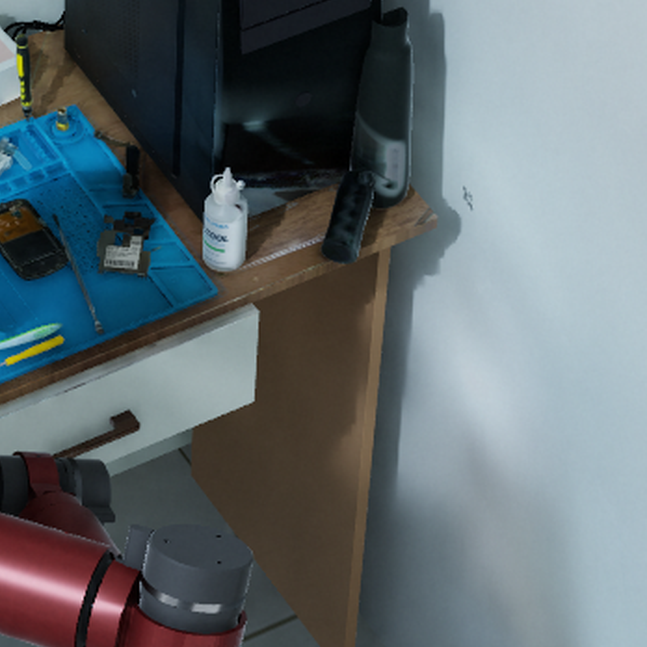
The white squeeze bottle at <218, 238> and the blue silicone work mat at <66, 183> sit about 0.7 ft from each other.
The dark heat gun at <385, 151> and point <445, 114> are 0.3 ft apart.
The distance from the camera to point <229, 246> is 13.0 ft.
